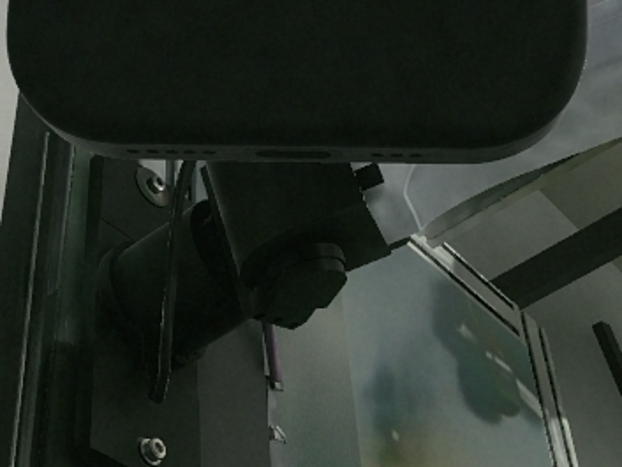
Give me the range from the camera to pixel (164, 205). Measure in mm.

Approximately 703 millimetres

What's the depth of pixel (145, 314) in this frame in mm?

Approximately 608 millimetres

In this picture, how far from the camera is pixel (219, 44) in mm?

Approximately 164 millimetres

